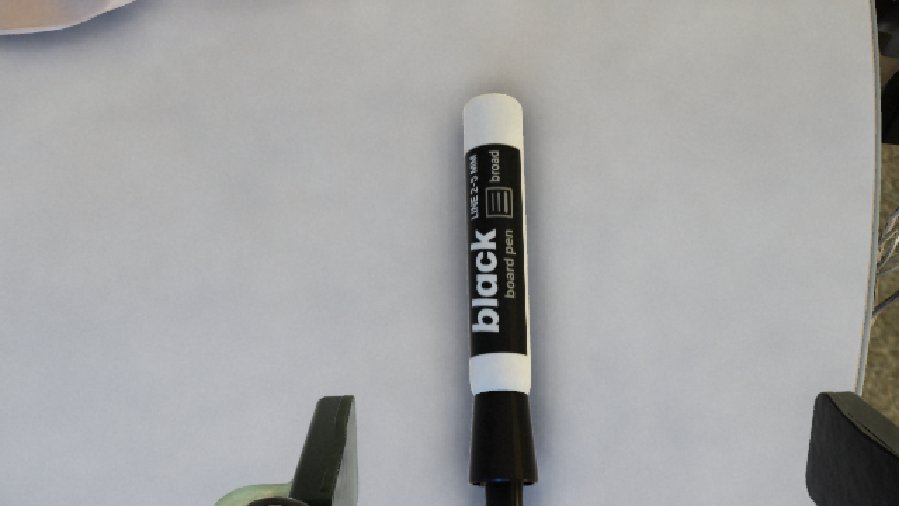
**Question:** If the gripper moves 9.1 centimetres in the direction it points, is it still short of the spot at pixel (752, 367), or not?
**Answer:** No.

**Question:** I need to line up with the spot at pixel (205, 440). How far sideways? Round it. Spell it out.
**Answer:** Left nine centimetres.

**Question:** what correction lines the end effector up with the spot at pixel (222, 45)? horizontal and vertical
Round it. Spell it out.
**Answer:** Left ten centimetres, up seven centimetres.

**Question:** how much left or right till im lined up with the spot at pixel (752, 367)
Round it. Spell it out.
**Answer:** Right seven centimetres.

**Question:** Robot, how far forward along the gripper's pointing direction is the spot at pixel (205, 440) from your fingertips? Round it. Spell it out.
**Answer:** Six centimetres.

